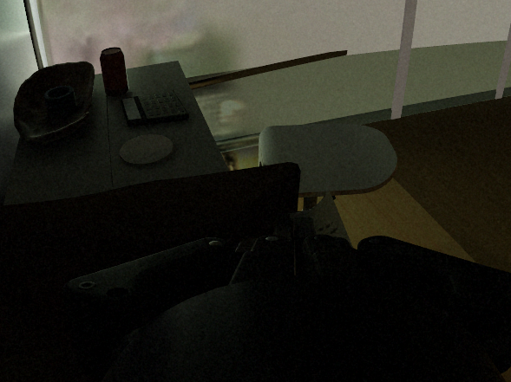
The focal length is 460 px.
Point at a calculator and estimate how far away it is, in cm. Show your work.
Pixel: (158, 111)
Endpoints: (124, 113), (182, 104)
Size in the image = √((182 − 124)² + (113 − 104)²) = 59 px
Real size ≈ 14.3 cm
Depth = focal length × real size ÷ size in the image = 460 × 14.3 ÷ 59 = 111.5 cm
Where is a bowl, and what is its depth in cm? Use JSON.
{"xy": [32, 115], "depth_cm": 100.6}
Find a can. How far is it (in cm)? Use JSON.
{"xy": [113, 82], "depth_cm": 111.5}
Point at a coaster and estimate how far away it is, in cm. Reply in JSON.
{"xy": [136, 150], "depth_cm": 91.7}
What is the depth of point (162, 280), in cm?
12.5
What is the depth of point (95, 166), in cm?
87.4
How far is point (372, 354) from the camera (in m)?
0.044
